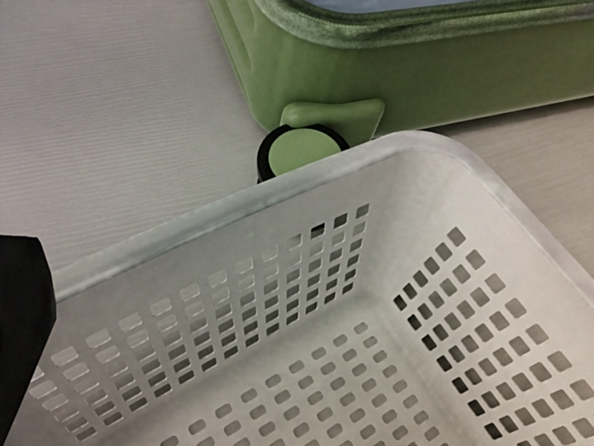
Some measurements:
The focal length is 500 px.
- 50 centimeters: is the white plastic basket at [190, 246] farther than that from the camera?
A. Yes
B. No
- B.
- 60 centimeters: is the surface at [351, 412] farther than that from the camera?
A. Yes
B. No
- B.
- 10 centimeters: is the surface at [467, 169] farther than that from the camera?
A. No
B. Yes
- B.
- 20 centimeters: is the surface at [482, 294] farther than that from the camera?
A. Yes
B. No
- A.
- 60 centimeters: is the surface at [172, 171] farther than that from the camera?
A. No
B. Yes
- A.
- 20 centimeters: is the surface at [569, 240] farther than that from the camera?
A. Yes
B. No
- A.
